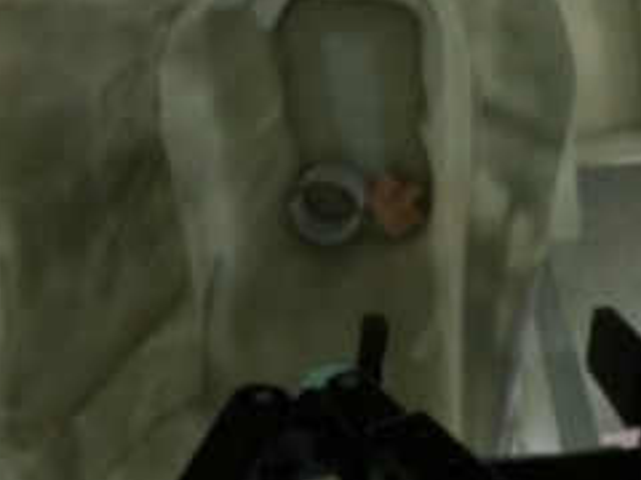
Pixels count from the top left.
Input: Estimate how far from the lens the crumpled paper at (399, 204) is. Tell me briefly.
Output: 39.0 centimetres, roughly.
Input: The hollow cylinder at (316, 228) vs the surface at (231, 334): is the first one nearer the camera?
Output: no
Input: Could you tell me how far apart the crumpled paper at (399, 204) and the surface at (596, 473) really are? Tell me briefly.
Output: 31.6 centimetres or so.
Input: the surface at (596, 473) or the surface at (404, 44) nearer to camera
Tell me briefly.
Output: Looks like the surface at (596, 473).
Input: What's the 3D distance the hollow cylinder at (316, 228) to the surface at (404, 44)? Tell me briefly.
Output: roughly 16.0 centimetres
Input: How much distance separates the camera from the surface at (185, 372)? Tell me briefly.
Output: About 26.8 centimetres from the camera.
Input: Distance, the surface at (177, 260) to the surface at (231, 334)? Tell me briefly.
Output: ~7.3 centimetres
